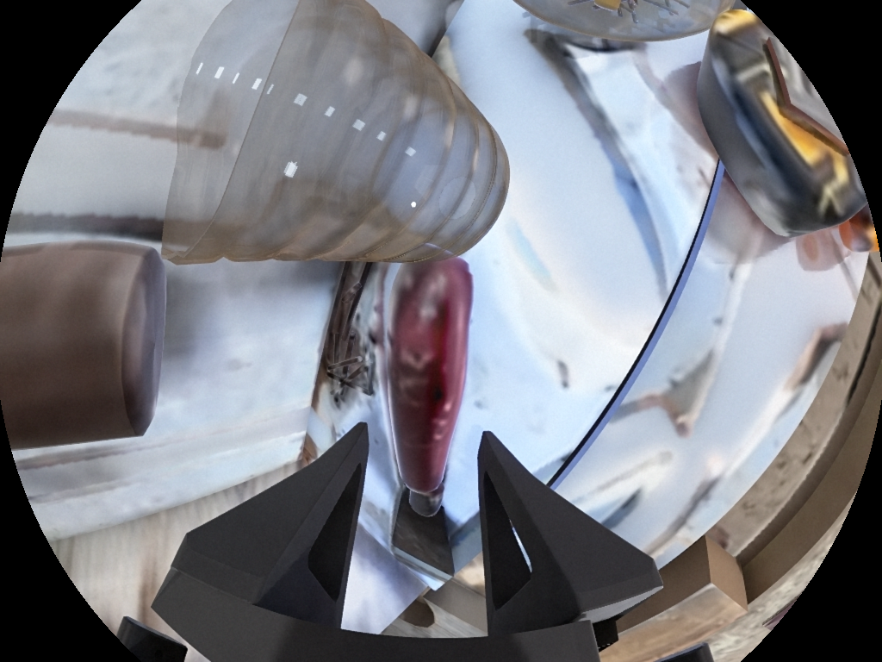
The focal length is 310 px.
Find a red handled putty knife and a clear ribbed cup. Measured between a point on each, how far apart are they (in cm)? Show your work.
Red handled putty knife: at (419, 527), depth ≈ 14.5 cm
Clear ribbed cup: at (350, 162), depth ≈ 4.2 cm
Difference in the image plane ≈ 13.4 cm
Depth difference = 14.5 - 4.2 = 10.3 cm
Distance = √(difference in the image plane² + depth difference²) = √(13.4² + 10.3²) = 16.9 cm
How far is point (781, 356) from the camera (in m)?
0.058
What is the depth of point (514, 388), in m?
0.112
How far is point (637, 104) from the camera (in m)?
0.072
